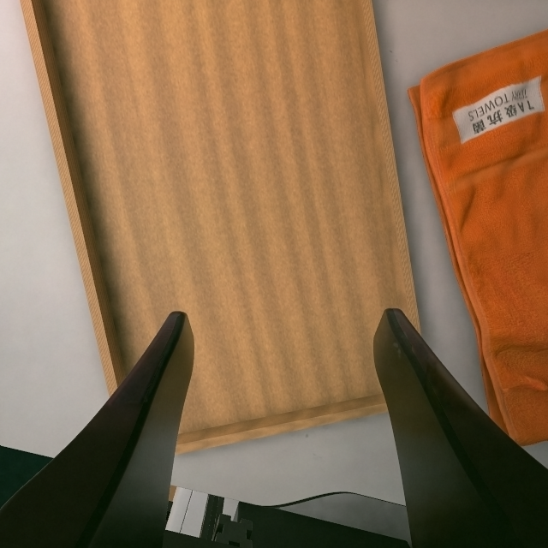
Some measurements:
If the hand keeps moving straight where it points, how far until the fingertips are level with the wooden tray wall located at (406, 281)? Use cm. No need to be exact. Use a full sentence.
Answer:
The gripper's remaining advance to be level with the wooden tray wall located at (406, 281) is 11 cm.
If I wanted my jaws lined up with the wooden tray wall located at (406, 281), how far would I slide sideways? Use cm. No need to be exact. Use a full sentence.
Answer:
The sideways correction needed to align the end effector with the wooden tray wall located at (406, 281) is 11 cm to the right.
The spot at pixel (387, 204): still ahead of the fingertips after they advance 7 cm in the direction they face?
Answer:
Yes
